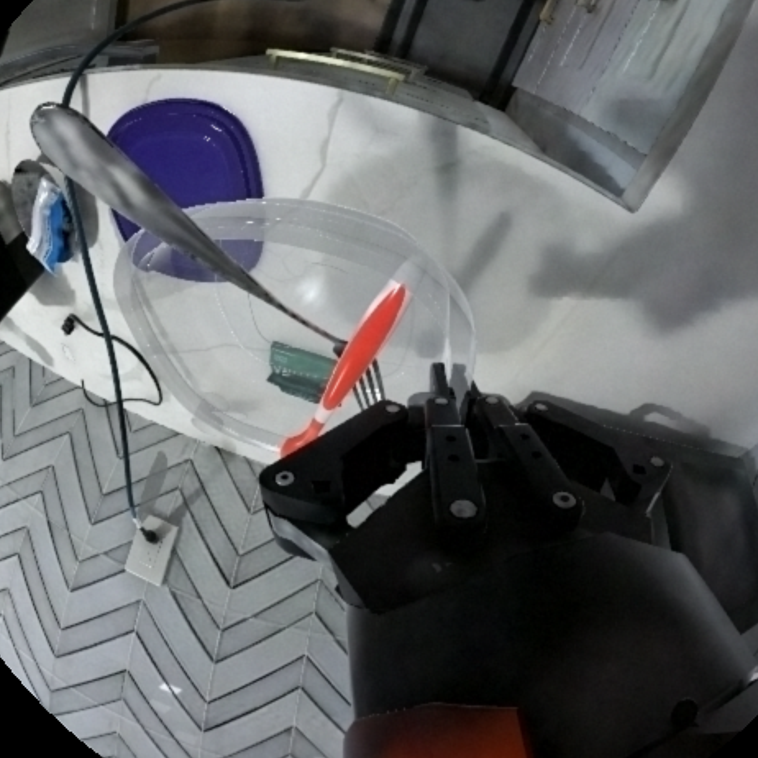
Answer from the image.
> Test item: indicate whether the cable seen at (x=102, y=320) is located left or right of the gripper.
Left
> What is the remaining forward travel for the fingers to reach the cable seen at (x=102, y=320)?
12.7 centimeters
